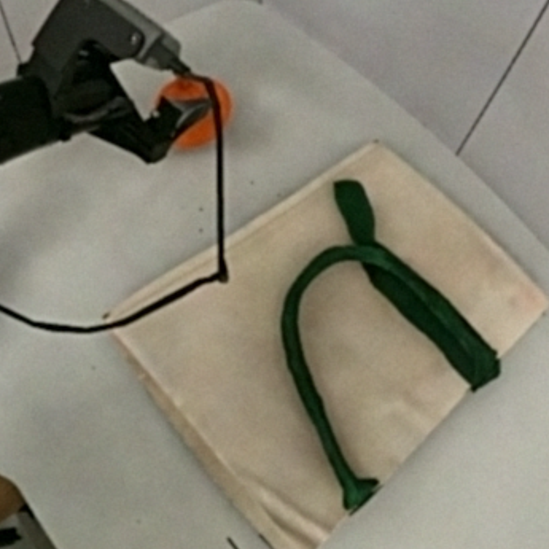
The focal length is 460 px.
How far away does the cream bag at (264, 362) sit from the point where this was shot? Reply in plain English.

As far as I can tell, the cream bag at (264, 362) is 0.362 metres from the camera.

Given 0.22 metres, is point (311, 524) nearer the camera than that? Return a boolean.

false

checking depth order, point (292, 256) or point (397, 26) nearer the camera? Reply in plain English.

Of point (292, 256) and point (397, 26), the one in front from the camera's view is point (292, 256).

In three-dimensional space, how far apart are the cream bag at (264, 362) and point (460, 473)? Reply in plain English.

The vector from the cream bag at (264, 362) to point (460, 473) has a length of 0.199 metres.

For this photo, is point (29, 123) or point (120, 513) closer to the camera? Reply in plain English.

For point (29, 123) versus point (120, 513), closer to the camera is point (29, 123).

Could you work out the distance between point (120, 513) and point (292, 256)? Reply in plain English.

Point (292, 256) lies at a distance from point (120, 513) of about 0.270 metres.

